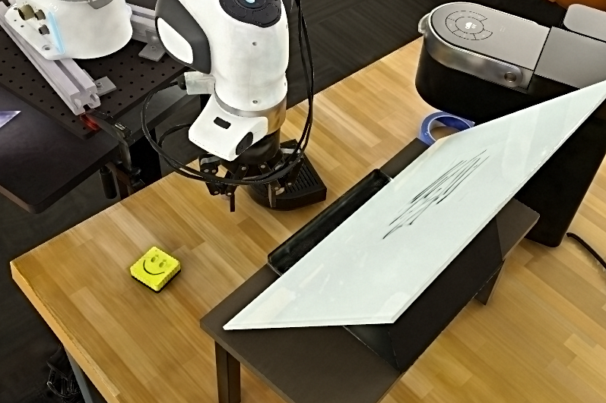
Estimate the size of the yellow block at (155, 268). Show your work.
True size: about 5.4 cm
Edges: (141, 283), (169, 255)
Apparent size = sqrt((169 - 141)^2 + (283 - 255)^2) = 40 px
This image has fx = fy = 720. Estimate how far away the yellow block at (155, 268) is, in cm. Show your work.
Distance = focal length * true size / apparent size = 720 * 5.4 / 40 = 97.2 cm
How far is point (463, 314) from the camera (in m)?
1.043
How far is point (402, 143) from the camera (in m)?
1.272
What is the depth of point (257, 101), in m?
0.849
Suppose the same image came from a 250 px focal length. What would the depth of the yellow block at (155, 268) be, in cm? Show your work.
Distance = focal length * true size / apparent size = 250 * 5.4 / 40 = 33.8 cm
